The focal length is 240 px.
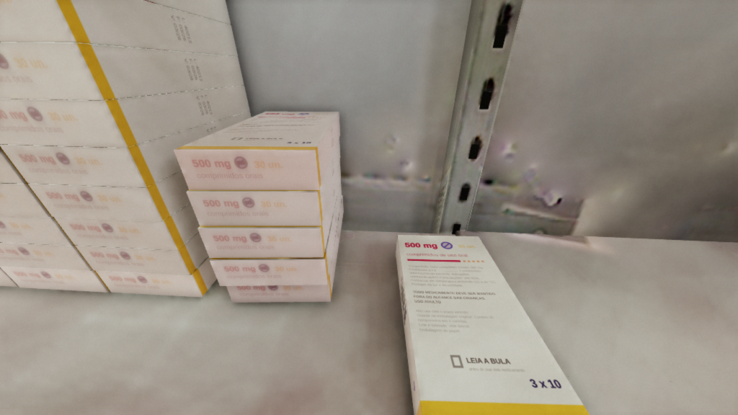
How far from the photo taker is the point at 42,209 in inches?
5.65

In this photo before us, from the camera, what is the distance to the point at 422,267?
0.573ft

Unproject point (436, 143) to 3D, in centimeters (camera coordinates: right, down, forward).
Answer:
(6.7, -6.4, 24.0)

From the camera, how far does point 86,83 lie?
0.353ft

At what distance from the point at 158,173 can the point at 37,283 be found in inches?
5.87

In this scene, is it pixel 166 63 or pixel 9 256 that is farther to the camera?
pixel 9 256

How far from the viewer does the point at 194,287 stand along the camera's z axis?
0.17 meters

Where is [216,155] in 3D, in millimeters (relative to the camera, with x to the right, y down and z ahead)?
(-76, -26, 121)

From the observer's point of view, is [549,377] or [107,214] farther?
[107,214]

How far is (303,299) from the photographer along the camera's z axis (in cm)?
17.2

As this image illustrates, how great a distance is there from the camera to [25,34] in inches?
3.93

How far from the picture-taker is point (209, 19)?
0.17m

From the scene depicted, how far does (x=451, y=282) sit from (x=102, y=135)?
0.21m

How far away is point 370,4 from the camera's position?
0.624 ft

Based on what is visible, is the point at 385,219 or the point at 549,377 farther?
the point at 385,219

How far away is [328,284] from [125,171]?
129 millimetres

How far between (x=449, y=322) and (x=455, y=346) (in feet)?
0.04
